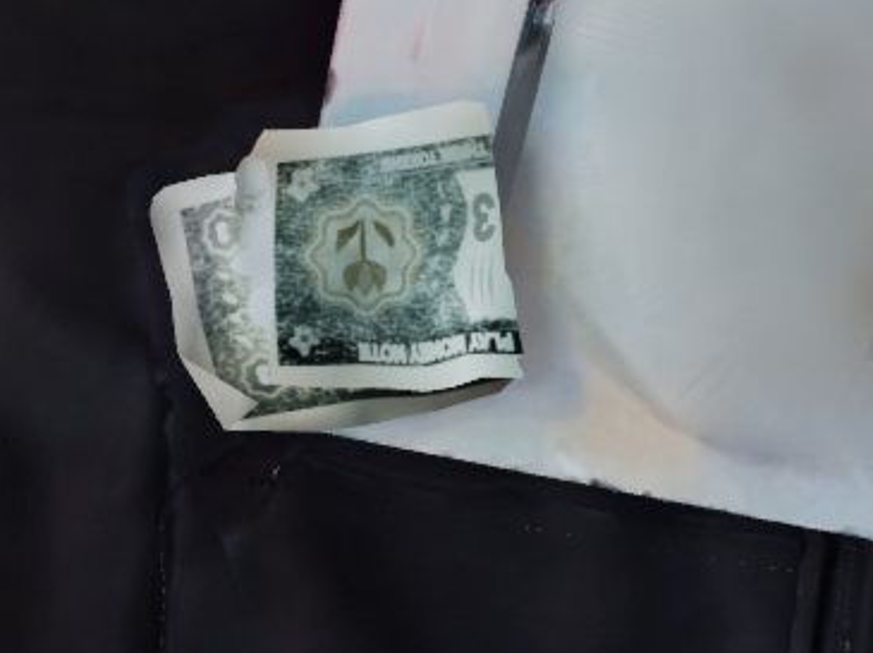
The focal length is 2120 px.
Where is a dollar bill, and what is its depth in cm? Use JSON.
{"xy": [355, 297], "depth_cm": 51.6}
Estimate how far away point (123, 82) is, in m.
0.542
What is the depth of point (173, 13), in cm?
54.6
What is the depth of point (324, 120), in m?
0.540
